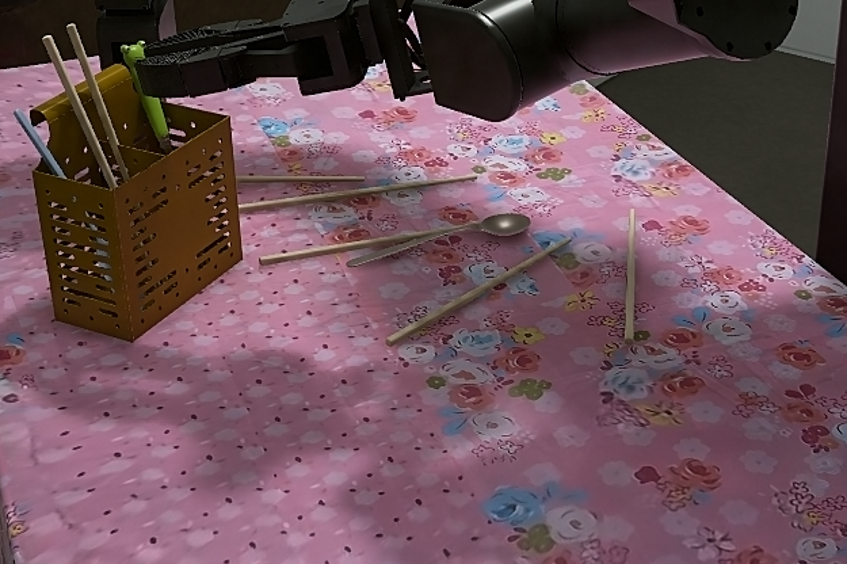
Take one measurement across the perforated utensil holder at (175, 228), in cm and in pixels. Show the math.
Physical span ≈ 21.2 cm
Edges: (123, 66), (147, 330)
Span in pixels = √((147 − 123)² + (330 − 66)²) = 265 px
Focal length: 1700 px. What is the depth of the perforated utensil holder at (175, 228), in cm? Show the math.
Distance from the camera = focal length × physical span ÷ span in pixels = 1700 × 21.2 ÷ 265 = 136.0 cm
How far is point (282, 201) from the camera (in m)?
1.503
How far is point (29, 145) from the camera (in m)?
1.621
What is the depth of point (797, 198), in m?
3.155
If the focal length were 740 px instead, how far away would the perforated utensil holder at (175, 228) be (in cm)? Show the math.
Distance from the camera = focal length × physical span ÷ span in pixels = 740 × 21.2 ÷ 265 = 59.2 cm
